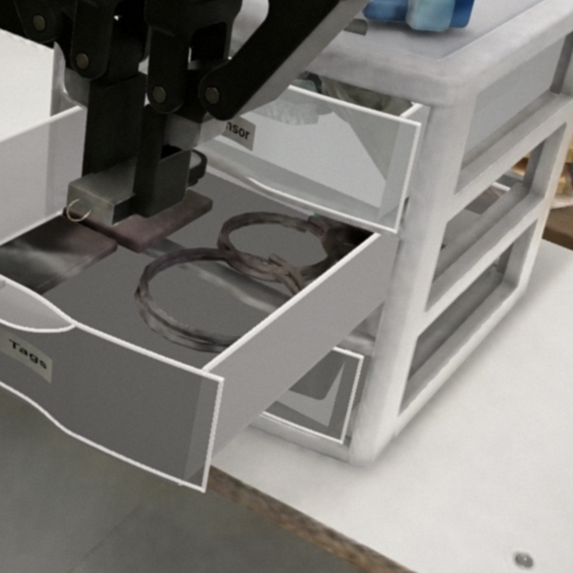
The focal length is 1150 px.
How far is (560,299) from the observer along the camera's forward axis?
2.058 feet

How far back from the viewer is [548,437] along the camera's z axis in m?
0.522

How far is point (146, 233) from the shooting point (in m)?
0.478

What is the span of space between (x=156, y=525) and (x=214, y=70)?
1.939ft

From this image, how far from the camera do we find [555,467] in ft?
1.656

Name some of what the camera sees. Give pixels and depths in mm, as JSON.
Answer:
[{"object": "grey rectangular block", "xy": [95, 189], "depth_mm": 356}, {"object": "blue rounded block", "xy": [439, 0], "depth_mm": 425}]

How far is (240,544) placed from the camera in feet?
2.806

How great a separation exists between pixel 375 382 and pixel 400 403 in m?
0.035

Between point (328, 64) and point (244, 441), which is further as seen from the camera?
point (244, 441)

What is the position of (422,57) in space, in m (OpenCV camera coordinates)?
(0.048, -0.080, 0.405)

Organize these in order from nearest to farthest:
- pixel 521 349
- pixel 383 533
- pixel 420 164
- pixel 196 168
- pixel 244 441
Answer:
pixel 196 168
pixel 420 164
pixel 383 533
pixel 244 441
pixel 521 349

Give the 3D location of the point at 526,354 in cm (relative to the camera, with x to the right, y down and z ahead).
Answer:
(11.9, 3.4, 57.7)

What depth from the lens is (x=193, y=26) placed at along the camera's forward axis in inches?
12.89

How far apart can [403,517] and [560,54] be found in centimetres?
24.1

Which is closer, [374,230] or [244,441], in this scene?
[374,230]

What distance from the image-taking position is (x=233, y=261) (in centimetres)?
47.5

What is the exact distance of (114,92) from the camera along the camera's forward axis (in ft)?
1.170

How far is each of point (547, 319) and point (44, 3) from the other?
1.148 ft
